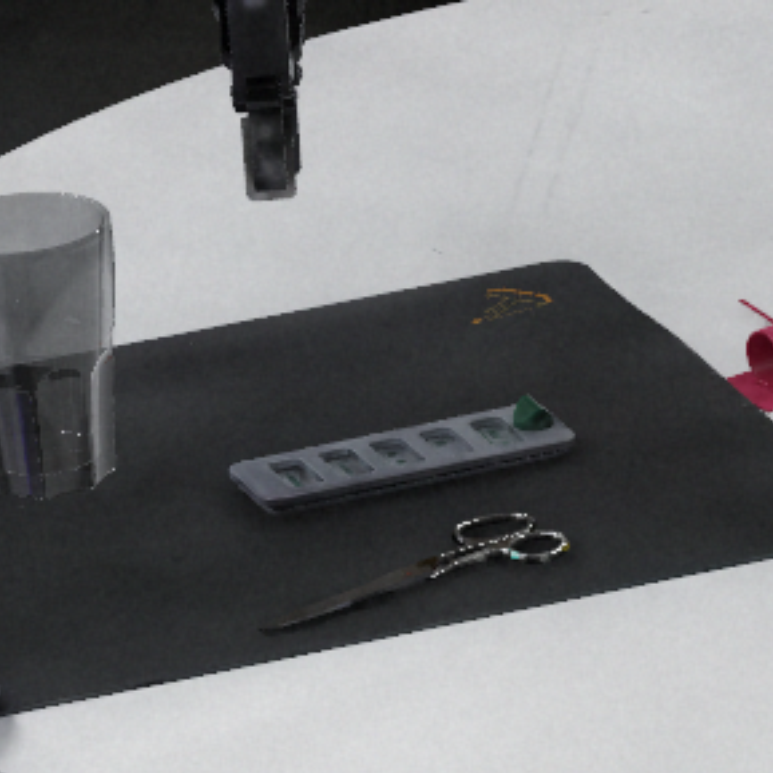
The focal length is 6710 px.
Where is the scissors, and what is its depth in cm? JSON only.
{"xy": [448, 560], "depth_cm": 287.1}
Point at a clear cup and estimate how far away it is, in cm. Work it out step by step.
Position in the image: (17, 324)
Endpoints: (17, 193), (55, 497)
Size in pixels = √((55 - 17)² + (497 - 193)²) = 306 px
Physical size ≈ 13.7 cm
Depth = focal length × physical size / size in pixels = 6710 × 13.7 / 306 = 300.4 cm
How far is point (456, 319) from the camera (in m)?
3.126
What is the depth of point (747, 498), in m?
2.916
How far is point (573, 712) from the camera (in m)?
2.731
